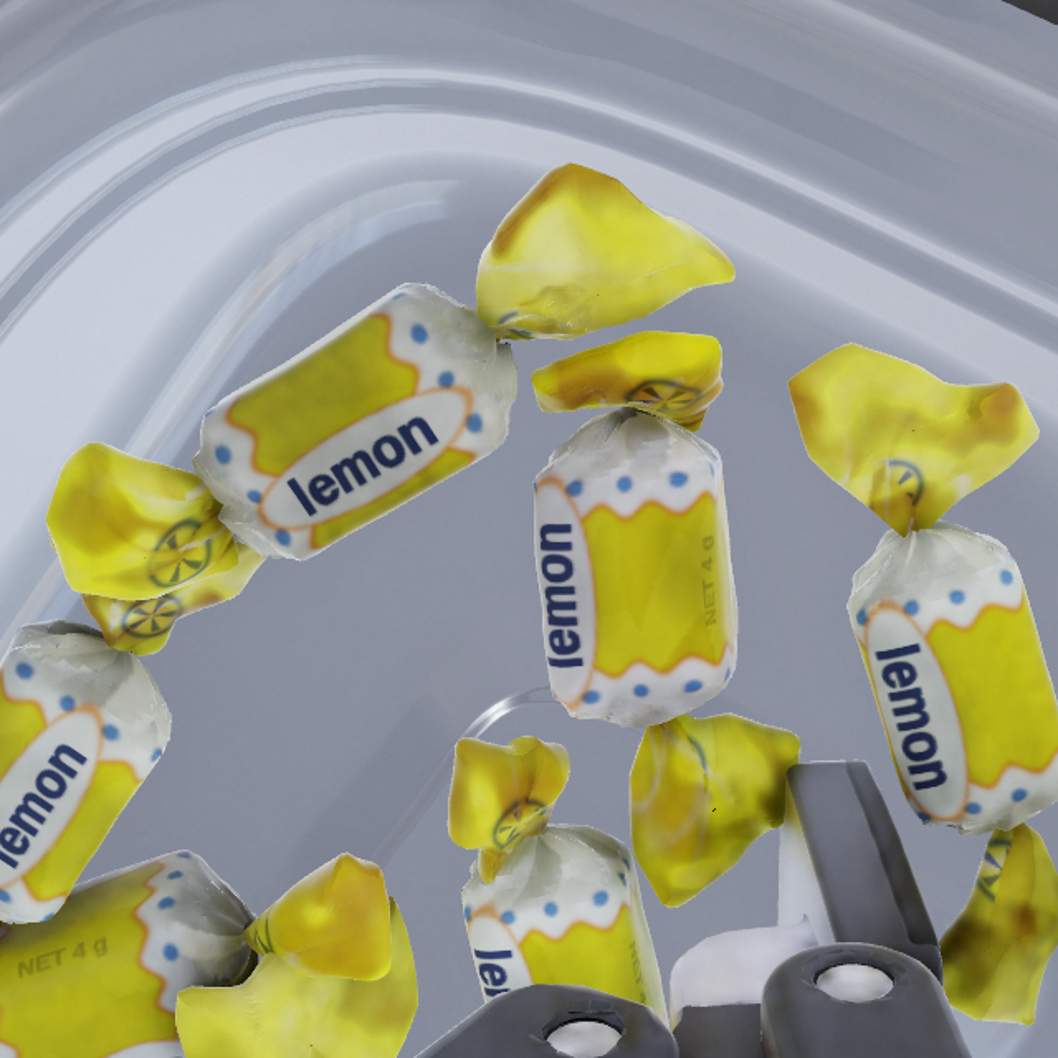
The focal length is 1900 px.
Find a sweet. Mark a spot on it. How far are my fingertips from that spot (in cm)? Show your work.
Where the fingertips would meet: at (986, 860), depth ≈ 16.9 cm
Sweet: at (1000, 751), depth ≈ 15.4 cm
Ahead = object depth - fingertip depth = 15.4 - 16.9 = -1.5 cm
Right of the fingertips ≈ -0.2 cm
Down from the fingertips ≈ -1.1 cm
Total distance = √(ahead² + right² + down²) = √((-1.5)² + (-0.2)² + (-1.1)²) = 1.9 cm
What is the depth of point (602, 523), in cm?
15.0
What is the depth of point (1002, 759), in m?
0.154
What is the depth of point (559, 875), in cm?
15.8
